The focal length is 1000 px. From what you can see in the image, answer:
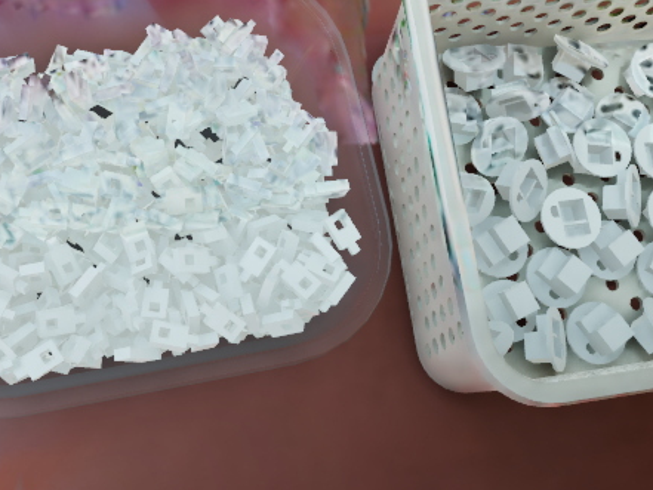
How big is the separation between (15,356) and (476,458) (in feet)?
0.778

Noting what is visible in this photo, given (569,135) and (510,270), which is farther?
(569,135)

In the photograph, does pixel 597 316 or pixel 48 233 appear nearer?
pixel 48 233

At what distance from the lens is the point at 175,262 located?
17.66 inches

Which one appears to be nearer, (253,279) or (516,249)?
(253,279)

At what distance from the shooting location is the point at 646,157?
1.837 feet

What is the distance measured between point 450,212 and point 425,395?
5.33 inches

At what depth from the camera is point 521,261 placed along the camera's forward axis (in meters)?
0.541

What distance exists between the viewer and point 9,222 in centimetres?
45.7

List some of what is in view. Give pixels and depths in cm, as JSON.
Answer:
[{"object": "white perforated plastic basket", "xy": [579, 382], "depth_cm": 41.0}]

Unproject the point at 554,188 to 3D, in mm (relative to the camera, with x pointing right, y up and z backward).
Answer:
(125, 31, -561)

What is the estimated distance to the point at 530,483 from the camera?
0.518 m

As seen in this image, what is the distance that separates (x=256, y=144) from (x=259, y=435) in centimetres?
14.3

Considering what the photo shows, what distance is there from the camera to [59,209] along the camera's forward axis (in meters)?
0.444

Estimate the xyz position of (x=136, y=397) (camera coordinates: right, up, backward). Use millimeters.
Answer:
(-93, -75, -482)

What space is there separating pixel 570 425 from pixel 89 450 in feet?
0.814

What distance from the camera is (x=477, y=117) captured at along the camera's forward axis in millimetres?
557

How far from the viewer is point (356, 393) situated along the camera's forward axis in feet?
1.669
